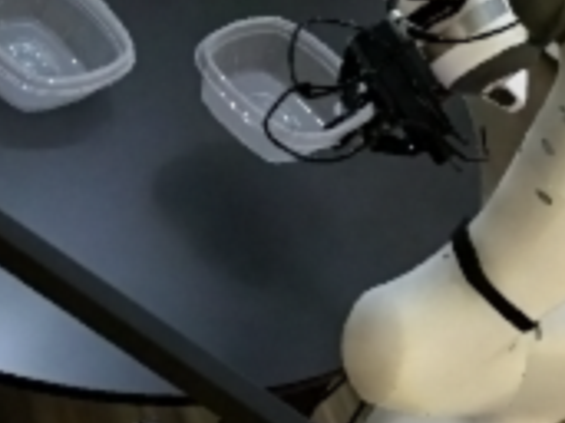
Where along the depth axis is the clear container @ (14, 90), counting from the camera?

The clear container @ (14, 90) lies at roughly 2.31 metres from the camera.

How much larger is the depth of the point at (256, 186) than that of the point at (239, 411)?

The difference in camera distance, the point at (256, 186) minus the point at (239, 411), is 1.05 metres.

Which is at less depth: the point at (563, 41) or the point at (196, 153)?

Between the point at (196, 153) and the point at (563, 41), the nearer to the camera turns out to be the point at (563, 41).

How far is the point at (401, 351) from me, looking through this camera?

The scene depth at the point at (401, 351) is 1.71 metres.

